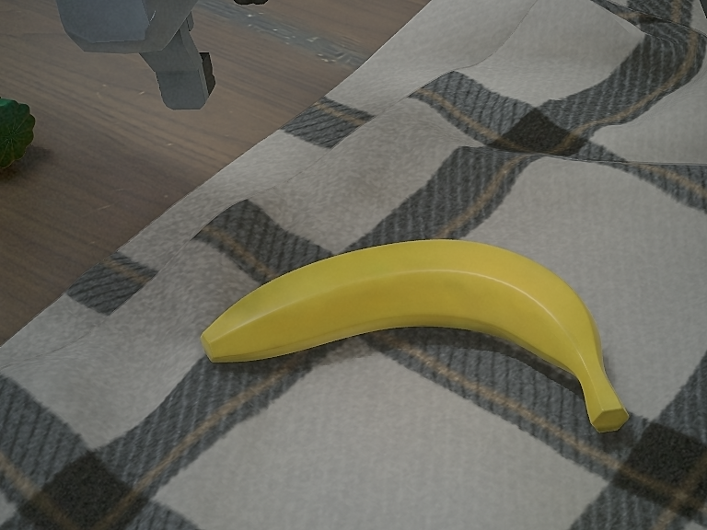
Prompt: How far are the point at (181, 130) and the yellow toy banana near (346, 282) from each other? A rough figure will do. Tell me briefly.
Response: ~20 cm

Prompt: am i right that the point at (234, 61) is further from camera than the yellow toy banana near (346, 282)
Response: Yes

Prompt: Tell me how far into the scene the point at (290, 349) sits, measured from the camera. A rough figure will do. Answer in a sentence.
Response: It's 61 cm away.

